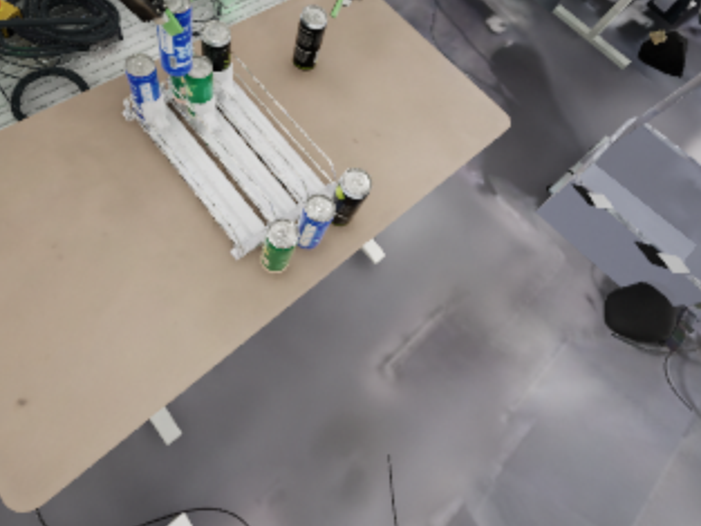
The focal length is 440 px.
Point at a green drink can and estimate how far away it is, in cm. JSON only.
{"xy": [287, 238], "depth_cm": 68.5}
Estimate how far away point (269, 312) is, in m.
0.762
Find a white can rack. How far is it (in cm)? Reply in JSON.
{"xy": [229, 211], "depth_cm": 81.6}
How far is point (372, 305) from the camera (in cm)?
174.5
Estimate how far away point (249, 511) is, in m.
1.397
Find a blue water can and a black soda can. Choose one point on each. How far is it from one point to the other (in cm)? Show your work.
Blue water can: pixel (175, 63), depth ≈ 69.6 cm
Black soda can: pixel (307, 61), depth ≈ 96.4 cm
Difference in the image plane ≈ 23.7 cm
Depth difference = 96.4 − 69.6 = 26.8 cm
Straight-line distance = √(difference in the image plane² + depth difference²) = √(23.7² + 26.8²) = 35.8 cm
